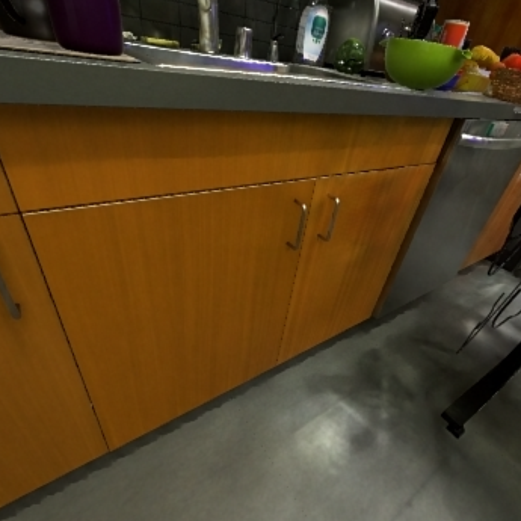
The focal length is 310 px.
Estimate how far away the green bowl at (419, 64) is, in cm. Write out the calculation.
Real size: about 16.7 cm
Edge pixels: (385, 61), (458, 70)
Apparent size = sqrt((458 - 385)^2 + (70 - 61)^2) = 74 px
Depth = focal length * real size / apparent size = 310 * 16.7 / 74 = 70.0 cm
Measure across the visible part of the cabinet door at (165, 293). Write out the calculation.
Real size: about 43.8 cm
Edge pixels: (65, 331), (301, 243)
Apparent size = sqrt((301 - 65)^2 + (331 - 243)^2) = 252 px
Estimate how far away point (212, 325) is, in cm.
67.1
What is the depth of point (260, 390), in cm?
100.5
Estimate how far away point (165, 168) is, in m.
0.430
